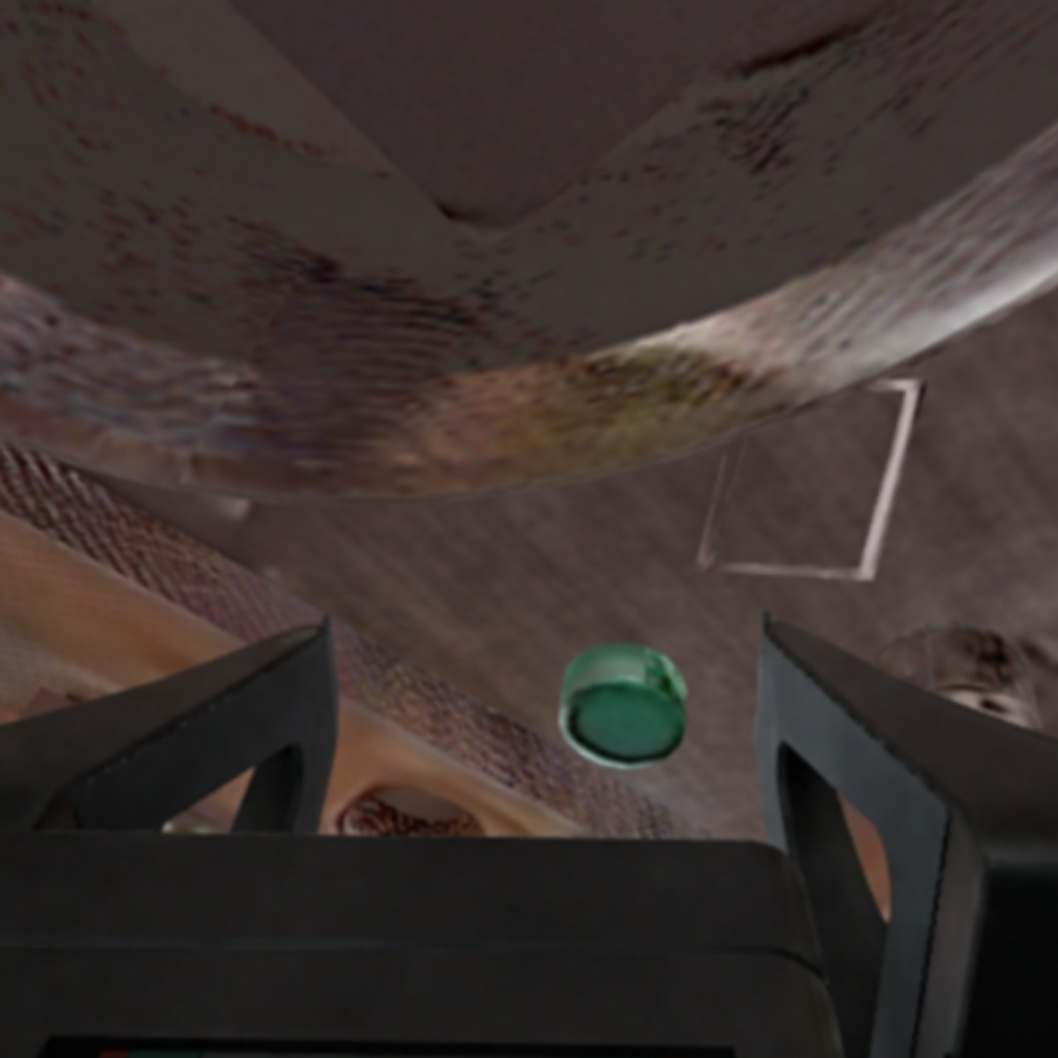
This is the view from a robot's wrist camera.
- how wide the green bottle cap at (606, 694) is in cm? Digits only.
= 3
- Where along the depth axis is the green bottle cap at (606, 694), counting from the camera in cm? Digits only.
= 25
